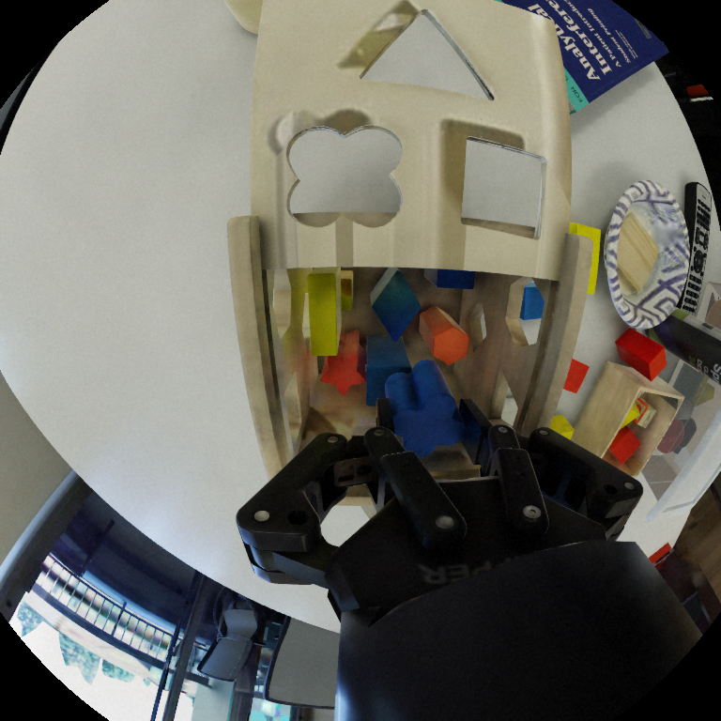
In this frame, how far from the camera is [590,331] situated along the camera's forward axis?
0.828 ft

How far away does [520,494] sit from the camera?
74 mm

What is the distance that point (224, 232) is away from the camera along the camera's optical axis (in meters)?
0.217

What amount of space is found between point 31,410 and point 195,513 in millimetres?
382

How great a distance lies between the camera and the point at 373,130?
0.607 ft

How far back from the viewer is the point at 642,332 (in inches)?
9.88

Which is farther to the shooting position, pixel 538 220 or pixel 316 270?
pixel 316 270

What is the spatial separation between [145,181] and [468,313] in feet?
1.006

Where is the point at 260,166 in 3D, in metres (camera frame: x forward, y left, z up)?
(0.089, 0.036, 0.070)

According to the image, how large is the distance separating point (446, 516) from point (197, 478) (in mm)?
378

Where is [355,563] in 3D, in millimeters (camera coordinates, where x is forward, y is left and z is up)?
(61, 1, -49)

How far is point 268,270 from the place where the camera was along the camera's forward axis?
0.114 m

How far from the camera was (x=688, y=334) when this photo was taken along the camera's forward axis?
176mm

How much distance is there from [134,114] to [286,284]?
25.9cm

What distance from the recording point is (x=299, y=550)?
0.069 metres

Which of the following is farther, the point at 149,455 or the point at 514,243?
the point at 149,455

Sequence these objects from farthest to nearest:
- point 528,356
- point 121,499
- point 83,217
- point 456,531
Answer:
point 121,499, point 83,217, point 528,356, point 456,531

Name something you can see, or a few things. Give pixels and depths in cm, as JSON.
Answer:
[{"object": "yellow block", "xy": [326, 293], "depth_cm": 14.6}, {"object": "patterned dish", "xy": [656, 203], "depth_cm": 16.7}, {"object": "red hexagon block", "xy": [452, 350], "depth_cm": 19.5}, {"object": "blue block", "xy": [420, 403], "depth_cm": 15.1}]
